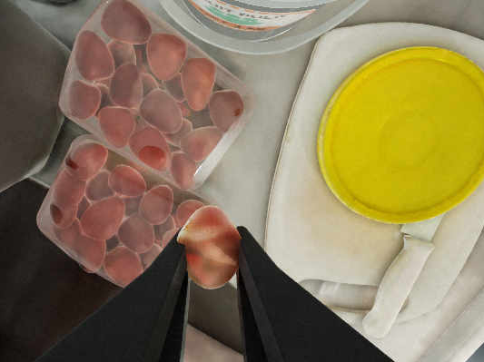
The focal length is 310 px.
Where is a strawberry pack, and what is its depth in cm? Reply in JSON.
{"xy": [174, 92], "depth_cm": 24.6}
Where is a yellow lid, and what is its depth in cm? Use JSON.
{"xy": [419, 153], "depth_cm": 29.8}
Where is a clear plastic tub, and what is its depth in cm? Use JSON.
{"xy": [240, 36], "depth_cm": 26.4}
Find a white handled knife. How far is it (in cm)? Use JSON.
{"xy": [406, 259], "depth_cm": 32.1}
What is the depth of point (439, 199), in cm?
30.6
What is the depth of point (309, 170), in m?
0.311
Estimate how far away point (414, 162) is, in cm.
30.0
